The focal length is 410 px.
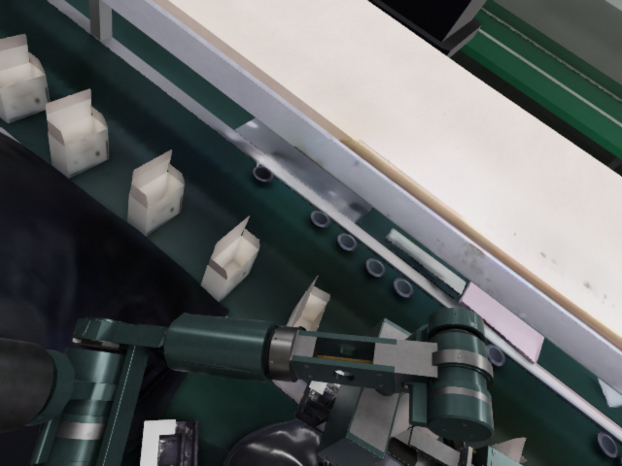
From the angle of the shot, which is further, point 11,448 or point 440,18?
point 440,18

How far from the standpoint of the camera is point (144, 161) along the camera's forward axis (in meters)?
0.974

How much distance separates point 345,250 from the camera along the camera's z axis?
3.325 feet

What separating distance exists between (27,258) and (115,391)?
1.159ft

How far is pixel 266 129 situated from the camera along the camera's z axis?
3.949ft

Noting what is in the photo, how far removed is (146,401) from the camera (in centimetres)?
67.5

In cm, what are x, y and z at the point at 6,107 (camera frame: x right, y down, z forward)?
(-65.5, -27.1, 87.4)

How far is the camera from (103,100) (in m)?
1.045

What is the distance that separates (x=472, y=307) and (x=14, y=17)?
1.457 m

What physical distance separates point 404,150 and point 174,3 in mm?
335

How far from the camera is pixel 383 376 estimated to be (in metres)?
0.323

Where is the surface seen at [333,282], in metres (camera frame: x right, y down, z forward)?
(0.054, 0.116, 0.962)

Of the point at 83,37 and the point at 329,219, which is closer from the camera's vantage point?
the point at 329,219

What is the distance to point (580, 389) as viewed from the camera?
1036 mm

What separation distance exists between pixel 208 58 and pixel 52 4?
1.044 m

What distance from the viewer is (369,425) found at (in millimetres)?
406

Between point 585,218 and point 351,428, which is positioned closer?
point 351,428

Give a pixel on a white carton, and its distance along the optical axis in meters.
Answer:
(221, 276), 0.763 meters
